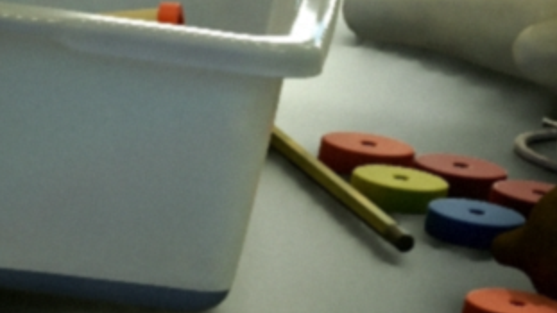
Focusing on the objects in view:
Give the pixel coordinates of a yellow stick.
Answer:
(350,197)

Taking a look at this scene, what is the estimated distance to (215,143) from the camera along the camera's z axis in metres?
1.65

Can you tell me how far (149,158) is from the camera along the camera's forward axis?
165.6 centimetres

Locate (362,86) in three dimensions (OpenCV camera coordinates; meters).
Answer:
(0.034, -0.028, 2.045)

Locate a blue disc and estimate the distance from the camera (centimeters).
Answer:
[452, 220], 181.4 centimeters

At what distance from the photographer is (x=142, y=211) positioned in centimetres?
166.3

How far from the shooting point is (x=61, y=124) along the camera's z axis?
1.65 metres

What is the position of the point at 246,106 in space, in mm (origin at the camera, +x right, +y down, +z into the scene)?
(-10, -16, 1653)

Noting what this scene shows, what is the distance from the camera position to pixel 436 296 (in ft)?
5.74

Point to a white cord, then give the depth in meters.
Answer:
(548, 135), 1.988 meters

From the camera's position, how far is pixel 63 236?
5.472 feet

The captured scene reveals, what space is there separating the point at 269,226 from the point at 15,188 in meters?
0.17

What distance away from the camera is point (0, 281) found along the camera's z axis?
5.506ft

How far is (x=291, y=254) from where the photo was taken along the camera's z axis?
177.8 cm
